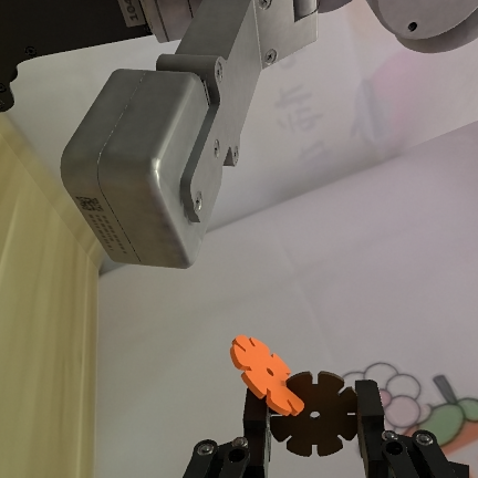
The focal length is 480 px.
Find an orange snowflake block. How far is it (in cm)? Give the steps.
Location: (242, 351)
Opposite edges: (232, 341), (301, 410)
Apparent size = √((301 - 232)² + (410 - 341)²) = 98 px
Actual size ≈ 3.2 cm
Distance from the camera = focal length · actual size / apparent size = 480 · 3.2 / 98 = 15.7 cm
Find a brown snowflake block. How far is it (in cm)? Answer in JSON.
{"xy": [324, 429], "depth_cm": 16.5}
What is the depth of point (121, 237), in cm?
12.3
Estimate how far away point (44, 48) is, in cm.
20.7
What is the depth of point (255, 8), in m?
0.165
